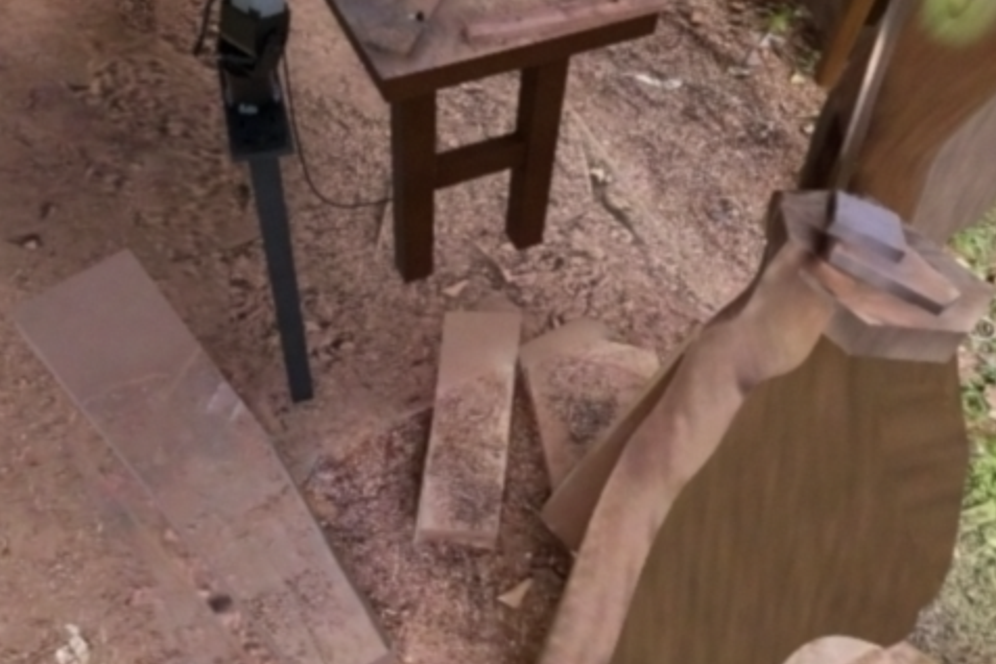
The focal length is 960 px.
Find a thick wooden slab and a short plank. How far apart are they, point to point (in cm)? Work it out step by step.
Thick wooden slab: pixel (736, 541), depth ≈ 135.1 cm
Short plank: pixel (481, 385), depth ≈ 194.0 cm
Difference in the image plane ≈ 39.7 cm
Depth difference = 194.0 − 135.1 = 58.9 cm
Straight-line distance = √(difference in the image plane² + depth difference²) = √(39.7² + 58.9²) = 71.0 cm
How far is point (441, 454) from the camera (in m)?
1.833
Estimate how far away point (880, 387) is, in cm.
124.9
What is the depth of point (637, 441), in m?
1.321
